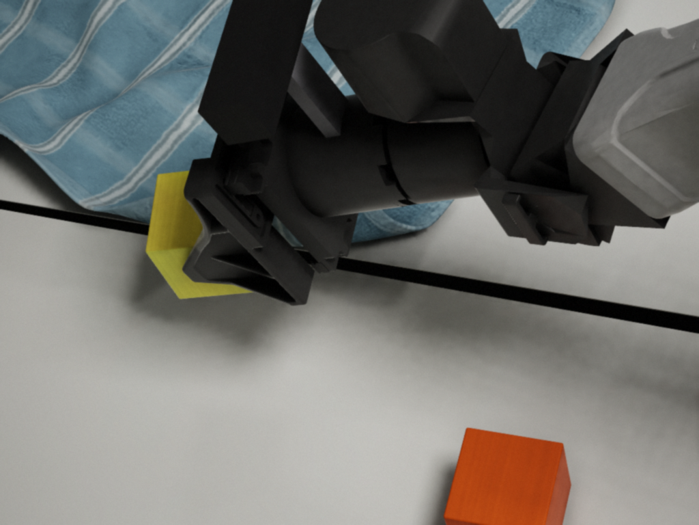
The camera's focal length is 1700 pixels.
What's the as-the-crow-flies distance from pixel x=495, y=413 to pixel x=521, y=400 in centimetres?
1.5 cm

Between pixel x=495, y=413 and pixel x=162, y=38, what's closest to the camera?
[A] pixel x=162, y=38
[B] pixel x=495, y=413
B

Tell me how far into the scene pixel x=176, y=310 sits, measured from the camera.
[A] 68.6 cm
[B] 98.9 cm
B

Is the gap between the camera and pixel x=86, y=456 smaller than 180 cm?
[A] Yes
[B] No
A

Quick one: depth of pixel x=482, y=431?
[A] 85.5 cm
[B] 186.9 cm
[C] 408.7 cm
A

